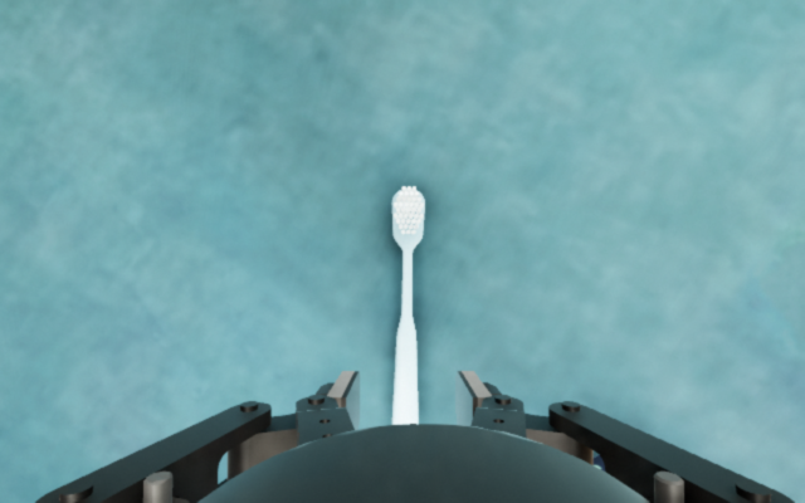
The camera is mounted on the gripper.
Operator: What translation, sideways and vertical only, points the jaws at point (432, 289)? Use m. Answer in a sentence.
Robot: Move 0.014m to the right and 0.039m up.
Operator: Camera view: point (527, 377) left or right of the gripper? Tell me briefly.
Robot: From what I can see, right.
Operator: What's the sideways correction so the jaws line up with point (804, 292)? Use m. Tell me briefly.
Robot: 0.213m to the right.
Operator: camera to point (527, 377) distance pls
Use m. Tell me briefly.
Robot: Maybe 0.225m.
Operator: How far in front of the tool tip does point (804, 292) sit along the gripper's pointing direction, ignoring sideways offset? Use m. Tell me briefly.
Robot: 0.060m.
Operator: Identify whether the end effector should move up or down in the wrist image to point at point (804, 292). Tell me briefly.
Robot: Up, in its own frame.
